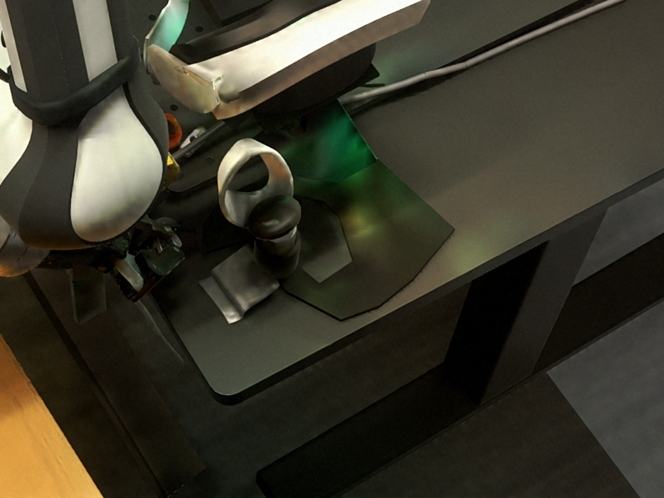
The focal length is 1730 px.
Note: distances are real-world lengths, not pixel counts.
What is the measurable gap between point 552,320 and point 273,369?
741 mm

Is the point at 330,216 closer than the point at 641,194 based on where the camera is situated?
Yes

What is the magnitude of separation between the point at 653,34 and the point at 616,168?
0.421ft

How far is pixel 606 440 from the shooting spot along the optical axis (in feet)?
6.897

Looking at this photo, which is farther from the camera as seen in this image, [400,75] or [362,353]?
[362,353]

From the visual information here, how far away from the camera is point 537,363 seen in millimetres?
2031

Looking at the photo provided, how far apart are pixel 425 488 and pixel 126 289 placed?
3.284 ft

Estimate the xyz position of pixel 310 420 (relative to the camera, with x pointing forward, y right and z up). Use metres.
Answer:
(2.081, -0.025, -0.207)

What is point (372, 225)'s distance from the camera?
4.086ft

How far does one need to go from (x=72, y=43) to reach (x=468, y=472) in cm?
133.1

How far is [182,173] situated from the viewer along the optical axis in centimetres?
124.3

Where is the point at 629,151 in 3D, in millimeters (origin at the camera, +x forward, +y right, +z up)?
(1299, 224, 73)

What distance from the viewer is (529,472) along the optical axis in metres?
2.074

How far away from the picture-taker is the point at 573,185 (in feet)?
4.203

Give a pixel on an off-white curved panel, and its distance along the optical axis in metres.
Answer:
[293, 75], 1.044 metres

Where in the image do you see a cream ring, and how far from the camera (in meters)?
(281,212), 1.133 meters

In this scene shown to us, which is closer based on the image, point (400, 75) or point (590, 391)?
point (400, 75)

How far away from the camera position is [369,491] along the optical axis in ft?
6.714

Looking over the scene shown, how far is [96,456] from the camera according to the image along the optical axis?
203.8cm
